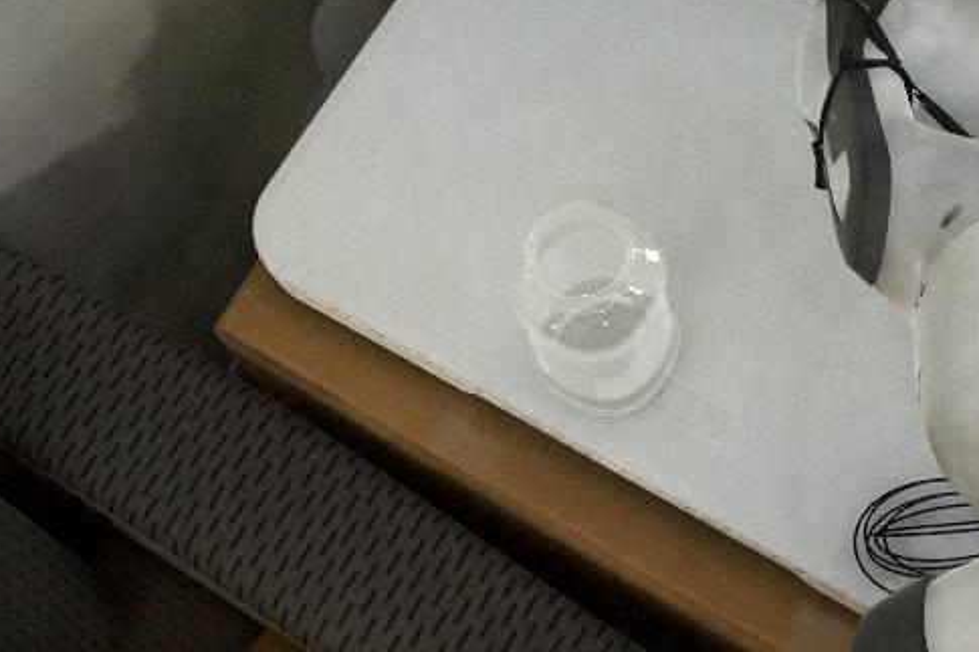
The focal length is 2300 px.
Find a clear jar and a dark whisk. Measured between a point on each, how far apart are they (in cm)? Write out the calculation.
Clear jar: pixel (586, 307), depth: about 124.9 cm
Dark whisk: pixel (879, 533), depth: about 130.3 cm
Difference in the image plane: about 21.1 cm
Depth difference = 130.3 - 124.9 = 5.4 cm
Distance = sqrt(difference in the image plane^2 + depth difference^2) = sqrt(21.1^2 + 5.4^2) = 21.8 cm
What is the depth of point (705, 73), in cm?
146.7
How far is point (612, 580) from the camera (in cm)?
148.3
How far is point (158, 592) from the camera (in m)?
1.625
